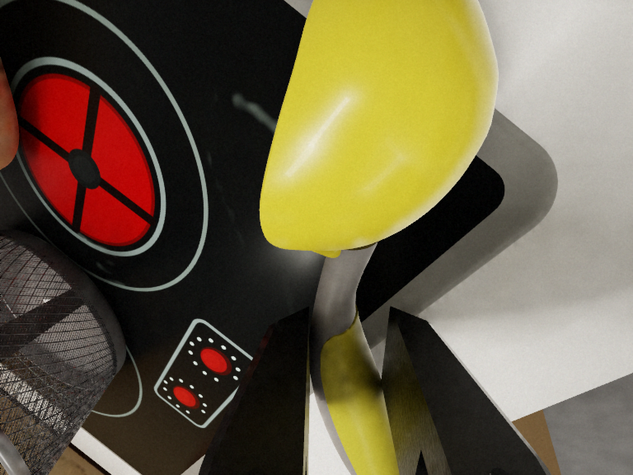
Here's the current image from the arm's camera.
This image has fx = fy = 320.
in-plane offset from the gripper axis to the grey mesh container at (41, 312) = Left 10.7 cm and down 1.5 cm
